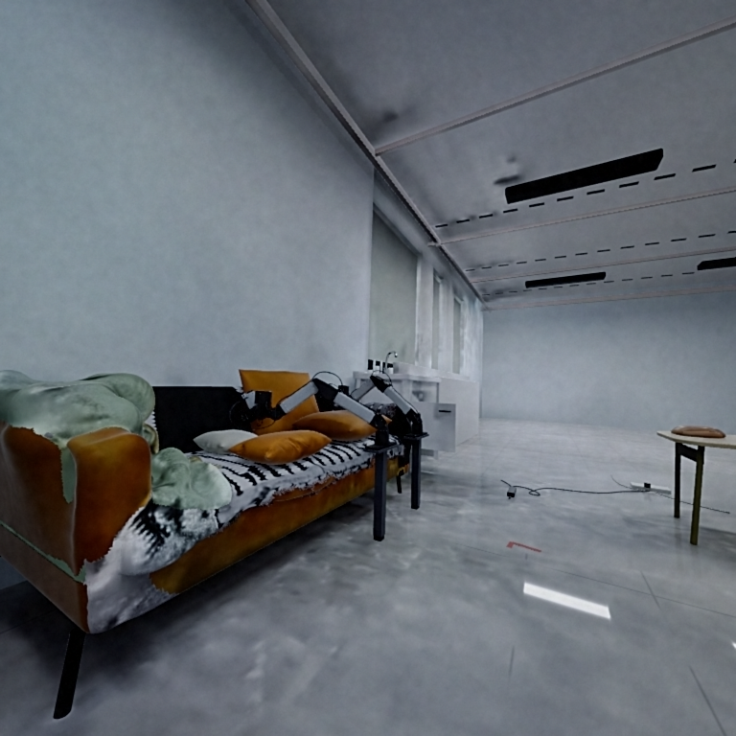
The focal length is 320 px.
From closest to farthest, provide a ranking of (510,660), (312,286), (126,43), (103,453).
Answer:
(103,453)
(510,660)
(126,43)
(312,286)

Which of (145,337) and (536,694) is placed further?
(145,337)

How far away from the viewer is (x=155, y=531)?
75.8cm

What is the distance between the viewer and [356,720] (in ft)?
2.203

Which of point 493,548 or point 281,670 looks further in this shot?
point 493,548

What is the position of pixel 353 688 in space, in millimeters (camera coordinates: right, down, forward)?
(-34, 736, 742)

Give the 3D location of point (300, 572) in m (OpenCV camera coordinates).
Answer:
(-0.250, 0.756, 1.193)

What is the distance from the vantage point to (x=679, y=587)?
3.854ft

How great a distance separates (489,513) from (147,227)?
2240mm

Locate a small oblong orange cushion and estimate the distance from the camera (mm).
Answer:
[301, 445], 1246 mm

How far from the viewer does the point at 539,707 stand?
71.1 cm

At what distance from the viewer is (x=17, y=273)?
1079 mm

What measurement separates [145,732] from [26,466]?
24.75 inches

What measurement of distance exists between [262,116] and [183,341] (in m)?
1.510

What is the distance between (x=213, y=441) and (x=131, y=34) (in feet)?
5.753

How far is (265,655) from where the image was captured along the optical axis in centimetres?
82.3

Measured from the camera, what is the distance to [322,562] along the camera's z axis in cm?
127.0

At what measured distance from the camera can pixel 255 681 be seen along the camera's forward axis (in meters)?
0.750
